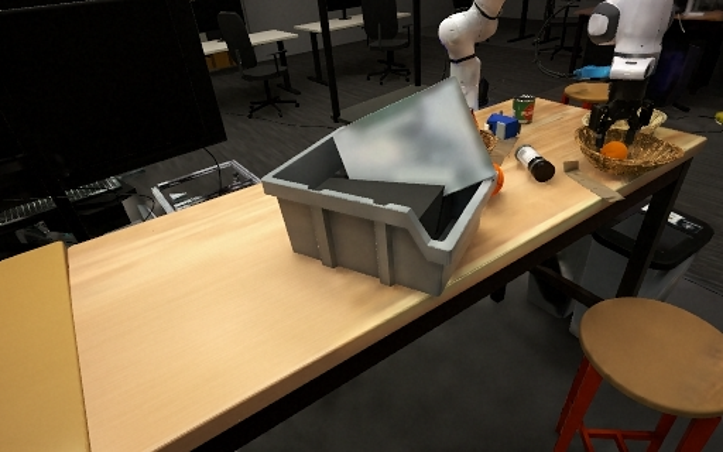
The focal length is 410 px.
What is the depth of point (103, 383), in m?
0.582
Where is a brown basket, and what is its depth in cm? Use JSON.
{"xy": [590, 153], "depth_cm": 95.5}
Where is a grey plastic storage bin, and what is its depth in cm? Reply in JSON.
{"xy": [383, 242], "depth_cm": 64.6}
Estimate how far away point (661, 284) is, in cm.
145.8
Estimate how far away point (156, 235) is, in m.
0.902
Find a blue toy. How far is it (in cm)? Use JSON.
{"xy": [506, 125], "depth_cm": 116.1}
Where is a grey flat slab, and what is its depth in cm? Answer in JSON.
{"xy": [453, 150], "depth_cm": 75.7}
